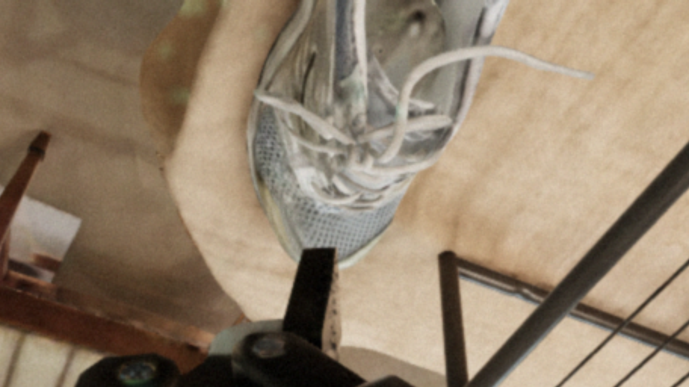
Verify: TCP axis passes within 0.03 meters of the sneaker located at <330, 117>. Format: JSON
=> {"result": false}
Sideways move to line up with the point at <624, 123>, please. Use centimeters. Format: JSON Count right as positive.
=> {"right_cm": 11.6}
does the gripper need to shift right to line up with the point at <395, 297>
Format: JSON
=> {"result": false}
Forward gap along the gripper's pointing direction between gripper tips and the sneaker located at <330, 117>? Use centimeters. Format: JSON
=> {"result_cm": 18.6}
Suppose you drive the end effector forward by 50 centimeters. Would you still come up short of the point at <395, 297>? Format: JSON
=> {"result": false}
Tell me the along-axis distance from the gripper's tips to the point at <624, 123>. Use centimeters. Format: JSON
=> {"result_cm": 30.6}
